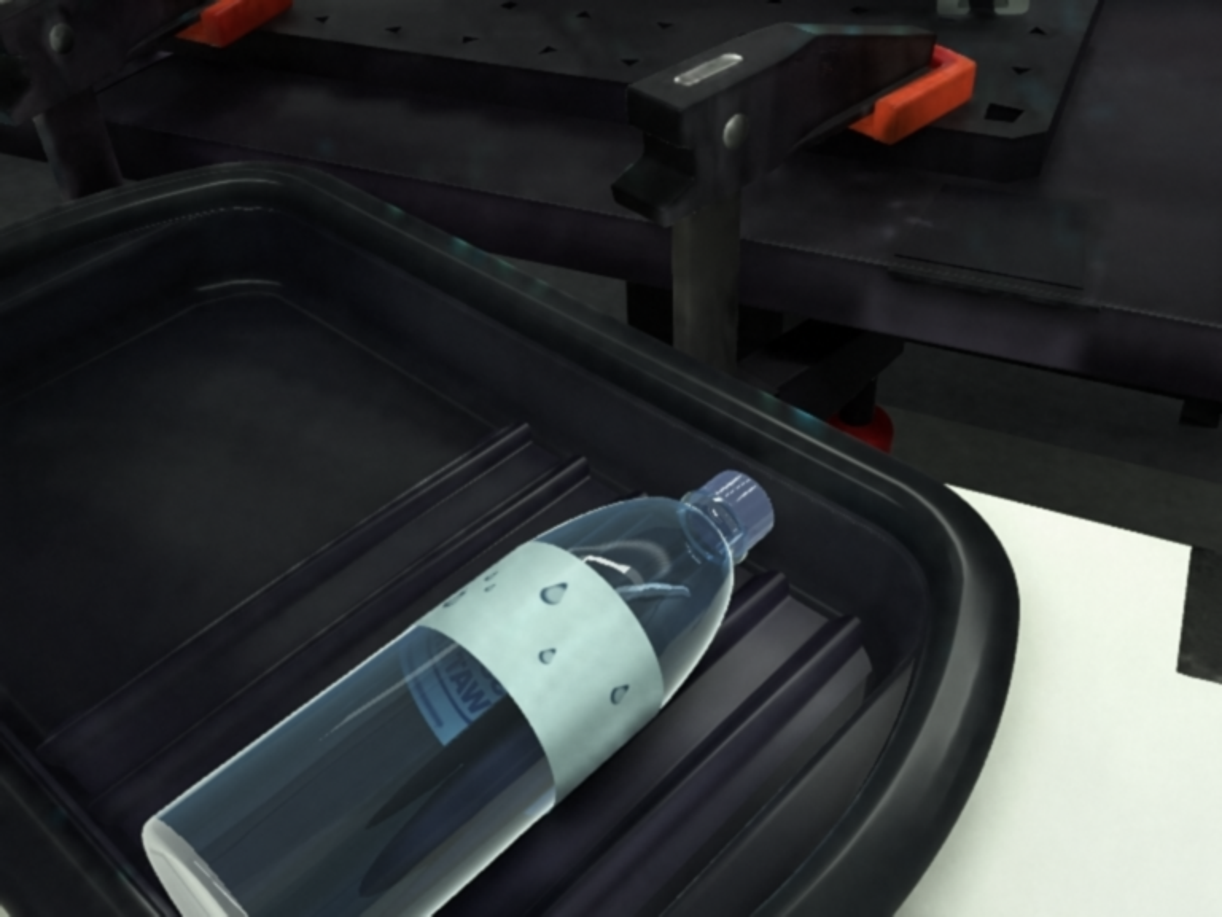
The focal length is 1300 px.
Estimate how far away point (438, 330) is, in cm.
29.7
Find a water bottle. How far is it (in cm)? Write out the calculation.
Position in the image: (548, 686)
Edge pixels: (413, 622), (550, 808)
Size in pixels = sqrt((550 - 413)^2 + (808 - 622)^2) = 231 px
Real size ≈ 3.5 cm
Distance = focal length * real size / size in pixels = 1300 * 3.5 / 231 = 19.7 cm
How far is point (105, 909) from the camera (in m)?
0.172
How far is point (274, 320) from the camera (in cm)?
32.3
